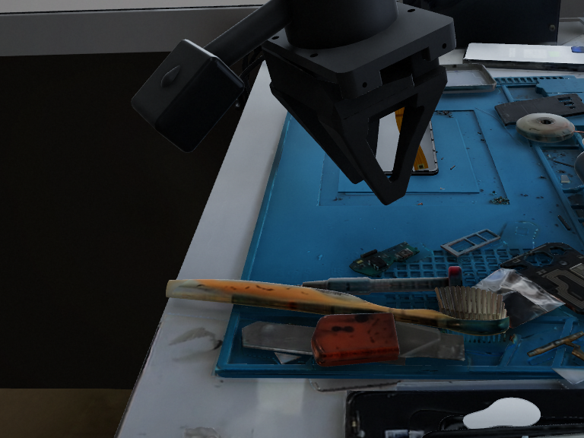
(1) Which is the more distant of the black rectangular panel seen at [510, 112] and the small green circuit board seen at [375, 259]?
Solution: the black rectangular panel
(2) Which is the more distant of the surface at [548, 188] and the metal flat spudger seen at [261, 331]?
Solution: the surface at [548, 188]
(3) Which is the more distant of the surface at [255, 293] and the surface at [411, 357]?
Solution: the surface at [255, 293]
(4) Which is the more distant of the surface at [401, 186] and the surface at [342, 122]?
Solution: the surface at [401, 186]
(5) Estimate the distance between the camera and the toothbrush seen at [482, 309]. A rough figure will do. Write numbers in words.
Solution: thirty-six centimetres
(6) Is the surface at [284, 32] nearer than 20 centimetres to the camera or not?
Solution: nope
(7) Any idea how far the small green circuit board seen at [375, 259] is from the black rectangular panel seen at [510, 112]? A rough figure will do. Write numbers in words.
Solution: twenty-eight centimetres
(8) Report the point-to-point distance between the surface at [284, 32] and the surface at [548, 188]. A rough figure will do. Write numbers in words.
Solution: twenty-six centimetres
